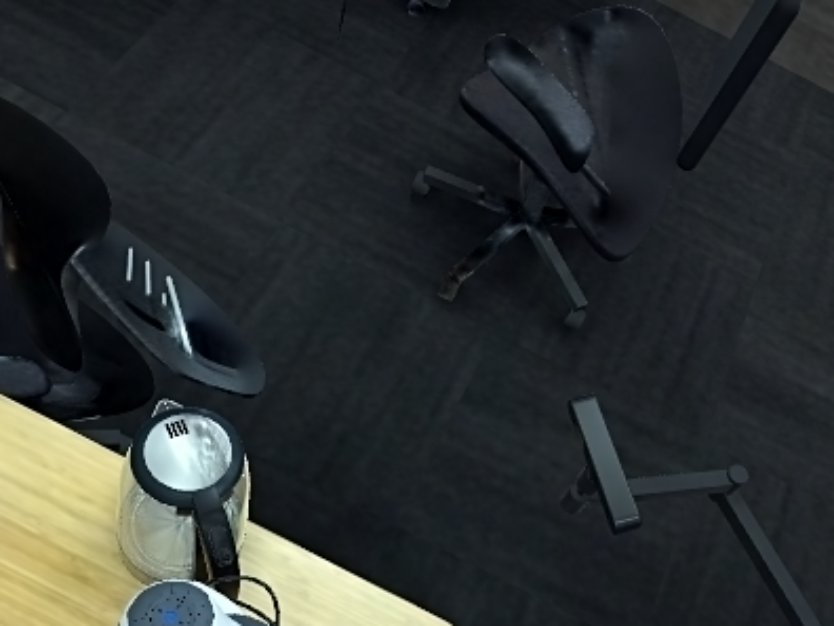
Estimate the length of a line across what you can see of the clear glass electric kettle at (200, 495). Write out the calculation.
True size ≈ 14.2 cm
Opposite edges: (118, 490), (248, 499)
Size in the image = sqrt((248 - 118)^2 + (499 - 490)^2) = 130 px
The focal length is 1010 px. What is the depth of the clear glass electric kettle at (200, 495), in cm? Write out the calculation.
Distance from the camera = focal length * true size / size in the image = 1010 * 14.2 / 130 = 110.3 cm
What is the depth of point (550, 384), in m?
2.547
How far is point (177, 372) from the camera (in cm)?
154.9
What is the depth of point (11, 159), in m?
1.484
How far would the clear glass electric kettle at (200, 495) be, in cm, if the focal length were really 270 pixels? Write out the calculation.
Distance from the camera = focal length * true size / size in the image = 270 * 14.2 / 130 = 29.5 cm
